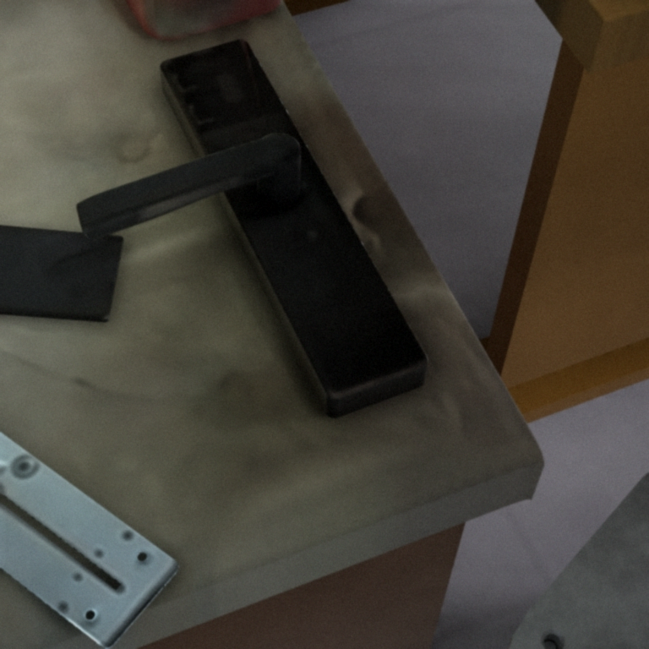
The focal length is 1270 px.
Q: How far off is the silver mounting plate at pixel column 90, row 531 from whoever took this picture?
a) 65.1 cm
b) 41.7 cm
A: a) 65.1 cm
Q: what is distance of the spot at column 95, row 269 to the camera
a) 74.2 cm
b) 45.2 cm
A: a) 74.2 cm
Q: The spot at column 638, row 486 or the spot at column 448, row 624: which one is farther away from the camera?
a) the spot at column 448, row 624
b) the spot at column 638, row 486
A: a) the spot at column 448, row 624
Q: Depth check: is the spot at column 106, row 77 in front of the spot at column 339, row 517 from the camera's point of view?
a) No
b) Yes
A: a) No
Q: Say the depth of the spot at column 29, row 403.
a) 69.5 cm
b) 34.9 cm
A: a) 69.5 cm
